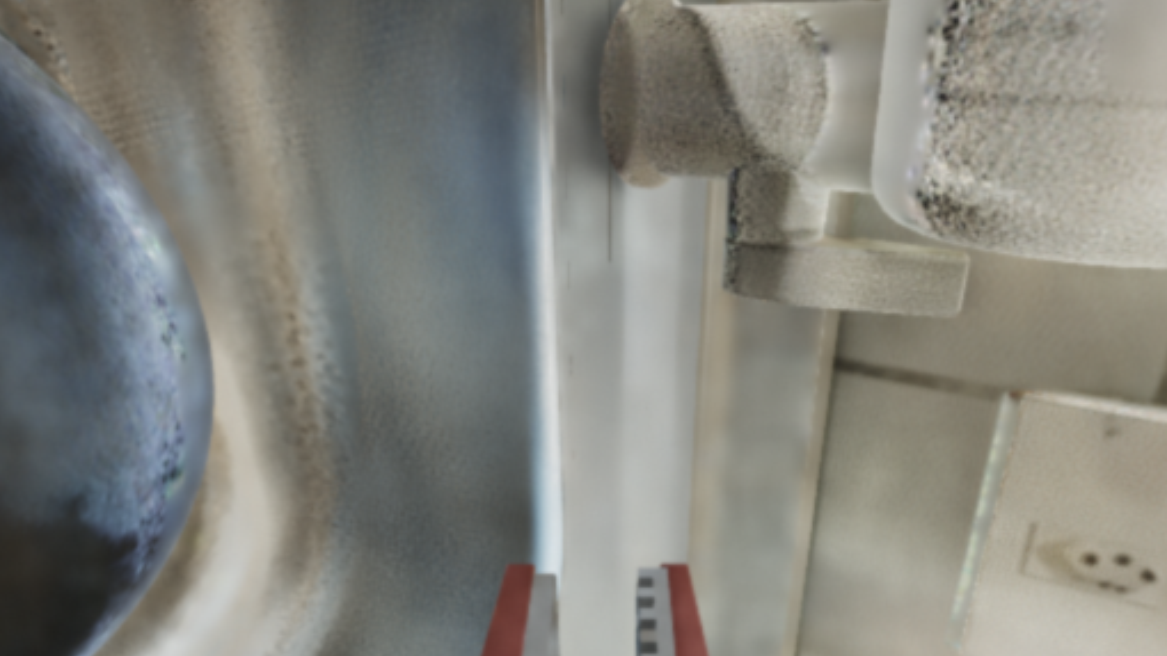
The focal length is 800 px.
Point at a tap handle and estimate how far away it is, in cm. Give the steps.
Location: (749, 268)
Edge pixels: (723, 263), (965, 281)
Apparent size = √((965 − 723)² + (281 − 263)²) = 243 px
Real size ≈ 6.6 cm
Depth = focal length × real size / apparent size = 800 × 6.6 / 243 = 21.7 cm
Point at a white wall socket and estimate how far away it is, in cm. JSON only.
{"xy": [1122, 597], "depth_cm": 28.8}
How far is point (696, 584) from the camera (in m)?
0.369
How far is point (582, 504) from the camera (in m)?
0.277
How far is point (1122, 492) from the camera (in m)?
0.274
